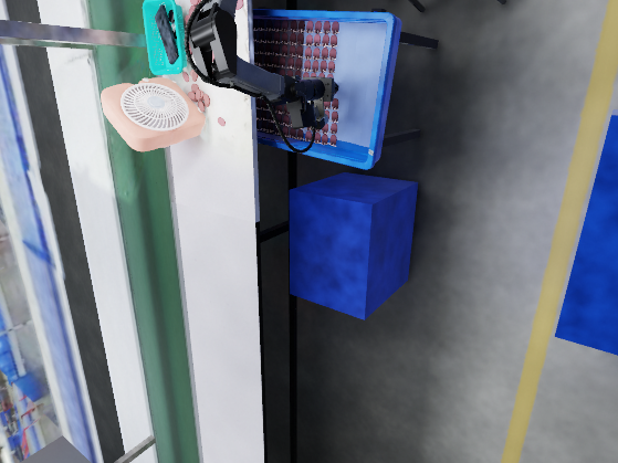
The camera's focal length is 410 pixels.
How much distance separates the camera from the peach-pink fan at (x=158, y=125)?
4.1ft
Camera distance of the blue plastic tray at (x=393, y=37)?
3.6ft
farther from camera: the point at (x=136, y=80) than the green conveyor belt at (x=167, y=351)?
No
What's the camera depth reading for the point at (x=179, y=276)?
5.6ft
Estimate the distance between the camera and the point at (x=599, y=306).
4.0ft
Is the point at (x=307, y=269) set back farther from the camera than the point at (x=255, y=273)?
Yes
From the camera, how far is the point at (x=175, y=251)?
5.5ft
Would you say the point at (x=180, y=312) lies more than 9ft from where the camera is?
No
